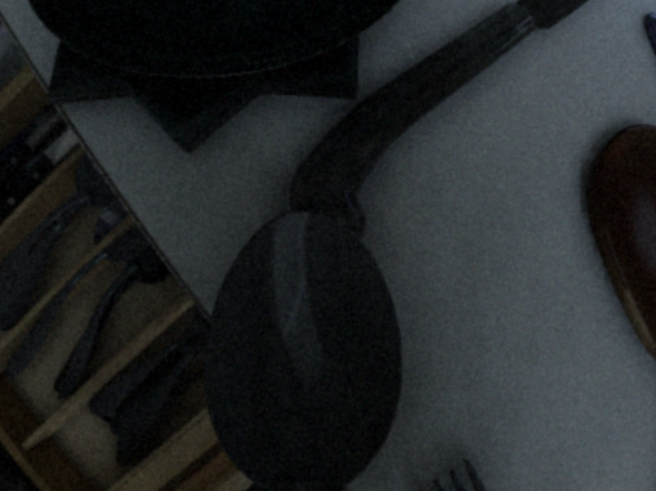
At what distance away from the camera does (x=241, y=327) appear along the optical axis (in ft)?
0.327

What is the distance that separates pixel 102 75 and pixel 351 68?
0.081 metres

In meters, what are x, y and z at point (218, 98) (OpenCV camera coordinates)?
(-0.033, -0.046, 0.135)

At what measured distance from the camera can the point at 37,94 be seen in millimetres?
297

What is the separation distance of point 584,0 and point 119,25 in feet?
0.581

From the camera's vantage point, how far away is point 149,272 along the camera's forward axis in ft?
0.982

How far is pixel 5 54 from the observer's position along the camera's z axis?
0.296 meters

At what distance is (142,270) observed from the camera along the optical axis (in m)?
0.293

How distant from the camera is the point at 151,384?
305mm

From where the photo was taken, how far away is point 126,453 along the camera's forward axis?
0.961ft

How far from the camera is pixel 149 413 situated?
29.7cm

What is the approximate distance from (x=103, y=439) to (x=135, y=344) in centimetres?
9.8

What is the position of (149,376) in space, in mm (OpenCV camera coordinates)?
(-126, 92, 302)

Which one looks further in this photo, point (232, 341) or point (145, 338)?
point (145, 338)

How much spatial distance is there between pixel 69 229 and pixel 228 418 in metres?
0.292

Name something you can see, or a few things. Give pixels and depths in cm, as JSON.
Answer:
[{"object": "wooden utensil", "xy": [650, 194], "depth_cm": 14.4}, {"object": "dark green dish", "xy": [205, 5], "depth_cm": 13.1}, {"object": "long serving utensil", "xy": [335, 161], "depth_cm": 13.0}, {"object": "grey spoon", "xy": [315, 415], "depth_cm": 10.2}]

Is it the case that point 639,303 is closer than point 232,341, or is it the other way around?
point 232,341

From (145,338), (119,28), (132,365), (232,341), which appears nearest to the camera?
(232,341)
